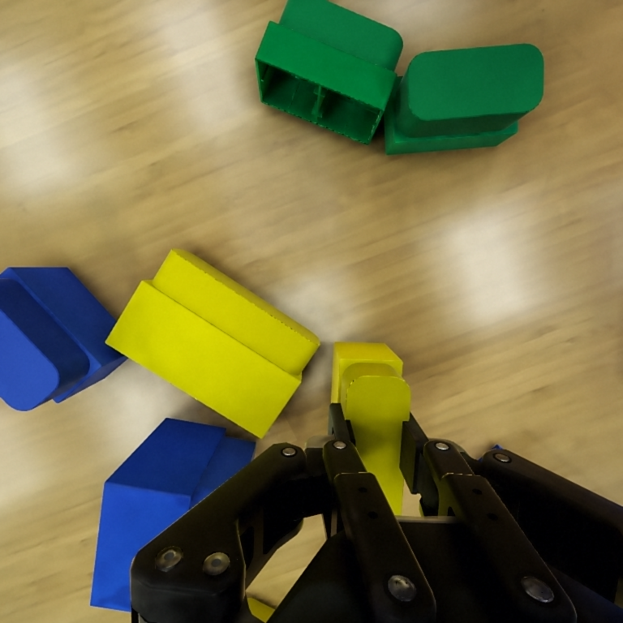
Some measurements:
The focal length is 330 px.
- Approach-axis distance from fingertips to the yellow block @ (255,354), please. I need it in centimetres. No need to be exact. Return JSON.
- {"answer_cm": 1}
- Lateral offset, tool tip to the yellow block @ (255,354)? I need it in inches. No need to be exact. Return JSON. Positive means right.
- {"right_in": -2}
